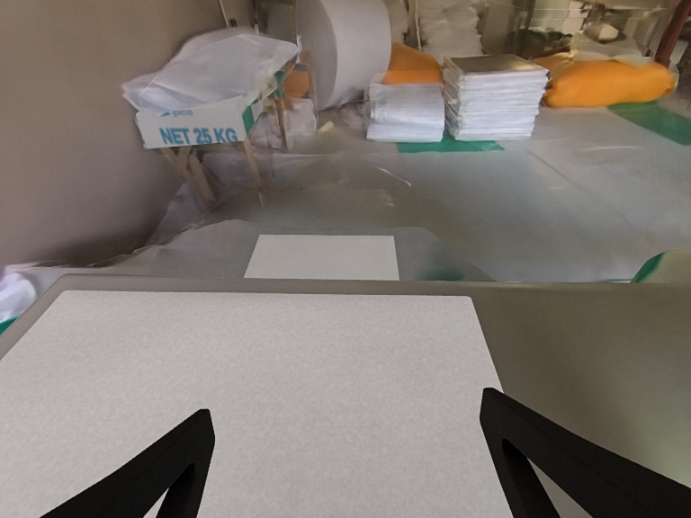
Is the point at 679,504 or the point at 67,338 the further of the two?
the point at 67,338

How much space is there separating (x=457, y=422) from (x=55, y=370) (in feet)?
1.096

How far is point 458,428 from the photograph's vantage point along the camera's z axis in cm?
24.4

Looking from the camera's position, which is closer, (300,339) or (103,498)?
(103,498)

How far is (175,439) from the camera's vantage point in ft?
0.282

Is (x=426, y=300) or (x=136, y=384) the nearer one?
(x=136, y=384)

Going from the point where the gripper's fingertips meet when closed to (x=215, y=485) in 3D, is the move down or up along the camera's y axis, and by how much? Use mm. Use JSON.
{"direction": "down", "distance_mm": 98}

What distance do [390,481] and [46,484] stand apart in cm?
22.9

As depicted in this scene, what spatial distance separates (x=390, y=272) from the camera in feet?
3.067

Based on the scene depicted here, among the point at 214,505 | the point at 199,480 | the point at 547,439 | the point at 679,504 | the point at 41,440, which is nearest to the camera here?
the point at 679,504

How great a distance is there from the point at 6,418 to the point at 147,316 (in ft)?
0.384

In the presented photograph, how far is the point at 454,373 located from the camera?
0.276m

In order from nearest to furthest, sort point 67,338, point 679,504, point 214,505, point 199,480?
1. point 679,504
2. point 199,480
3. point 214,505
4. point 67,338

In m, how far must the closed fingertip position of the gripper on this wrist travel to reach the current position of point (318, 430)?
0.156

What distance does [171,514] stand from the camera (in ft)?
0.287

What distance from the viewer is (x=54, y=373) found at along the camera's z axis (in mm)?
280

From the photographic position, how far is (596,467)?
0.063 m

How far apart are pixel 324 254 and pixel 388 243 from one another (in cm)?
20.3

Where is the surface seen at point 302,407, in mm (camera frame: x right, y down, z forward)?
(-33, 115, 257)

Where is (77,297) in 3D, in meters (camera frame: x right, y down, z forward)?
(-0.282, 0.040, 0.349)

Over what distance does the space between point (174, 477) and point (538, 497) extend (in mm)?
94

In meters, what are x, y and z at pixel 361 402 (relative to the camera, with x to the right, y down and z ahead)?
(0.012, 0.112, 0.259)

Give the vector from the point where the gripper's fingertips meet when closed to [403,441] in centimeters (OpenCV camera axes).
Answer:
(4.1, 8.0, 12.9)

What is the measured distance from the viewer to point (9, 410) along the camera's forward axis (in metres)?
0.257

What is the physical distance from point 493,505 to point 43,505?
286 millimetres

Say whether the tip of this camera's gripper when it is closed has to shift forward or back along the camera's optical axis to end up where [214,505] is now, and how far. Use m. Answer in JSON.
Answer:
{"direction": "forward", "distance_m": 0.100}

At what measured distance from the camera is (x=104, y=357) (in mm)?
291
